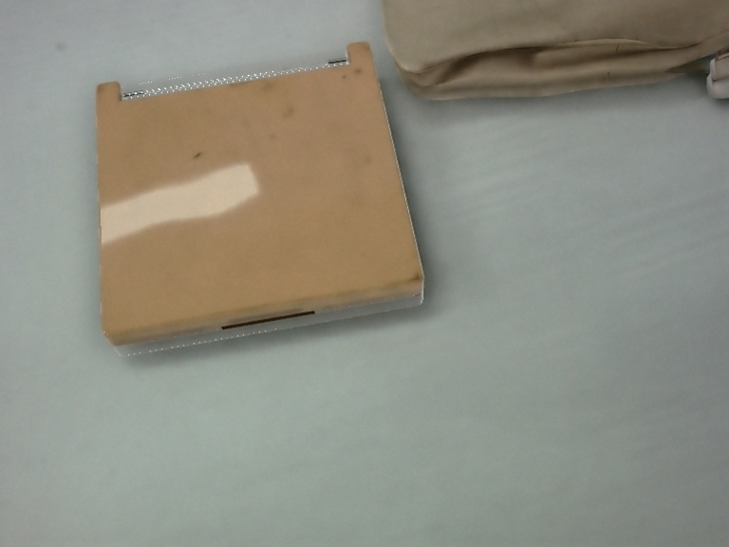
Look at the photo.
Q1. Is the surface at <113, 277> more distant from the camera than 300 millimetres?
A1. No

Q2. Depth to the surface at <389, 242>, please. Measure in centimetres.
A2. 17.7 centimetres

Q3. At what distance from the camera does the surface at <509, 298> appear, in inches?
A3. 7.2 inches

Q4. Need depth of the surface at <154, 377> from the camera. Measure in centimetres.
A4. 17.9 centimetres

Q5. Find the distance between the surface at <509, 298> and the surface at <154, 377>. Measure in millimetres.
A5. 79 millimetres

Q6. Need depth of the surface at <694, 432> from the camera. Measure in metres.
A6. 0.168 metres

